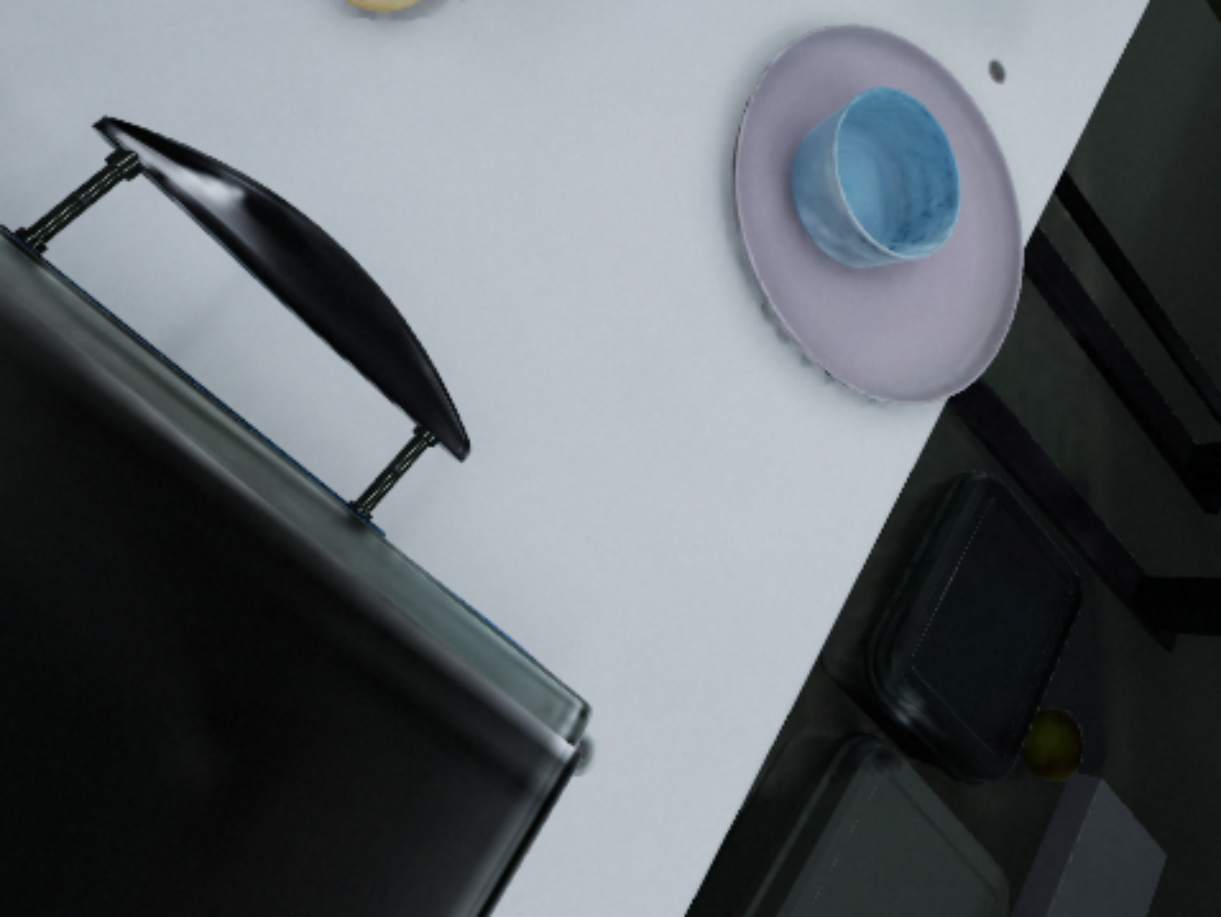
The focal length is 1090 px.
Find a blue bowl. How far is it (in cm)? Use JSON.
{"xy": [897, 205], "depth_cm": 77.3}
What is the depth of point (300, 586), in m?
0.313
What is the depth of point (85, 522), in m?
0.283
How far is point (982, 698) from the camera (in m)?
1.357
